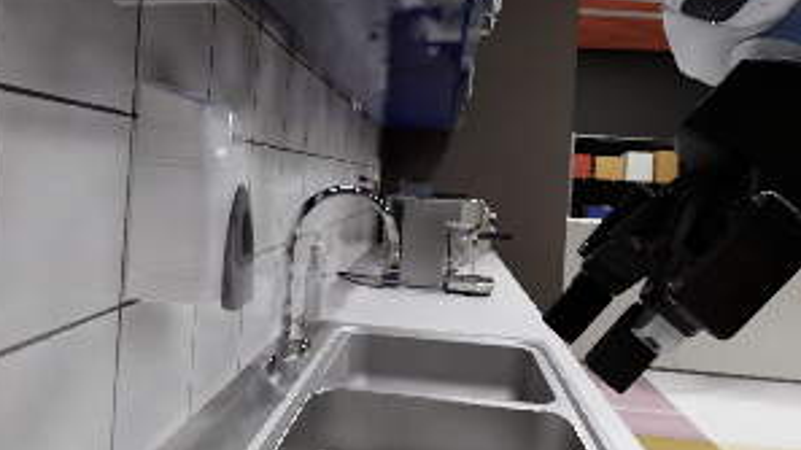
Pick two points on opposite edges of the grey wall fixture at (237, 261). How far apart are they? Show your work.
Real span ≈ 13.7 cm
Edges: (237, 185), (237, 309)
Span in the image = 309 - 185 = 124 px
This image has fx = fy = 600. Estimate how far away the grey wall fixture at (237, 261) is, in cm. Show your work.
Depth = focal length · real span / span in the image = 600 · 13.7 / 124 = 66.3 cm
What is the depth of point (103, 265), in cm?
59.1
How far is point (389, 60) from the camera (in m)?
1.380
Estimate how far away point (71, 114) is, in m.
0.524
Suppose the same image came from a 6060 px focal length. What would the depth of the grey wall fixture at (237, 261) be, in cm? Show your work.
Depth = focal length · real span / span in the image = 6060 · 13.7 / 124 = 669.5 cm
